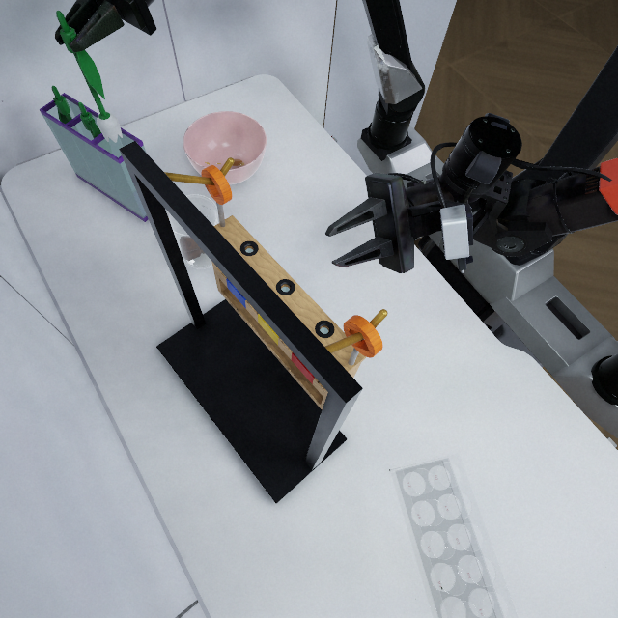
Is the artificial plant at (x=89, y=71) or the point at (x=526, y=355) the nearer one?
The artificial plant at (x=89, y=71).

If I drew a straight line from the point at (x=9, y=221) to the tulip at (x=103, y=125), how long would it be? A rough figure will do.
26 cm.

Give the depth of the tulip at (x=103, y=125) relative to the camera. A rough figure will do.
64 cm.

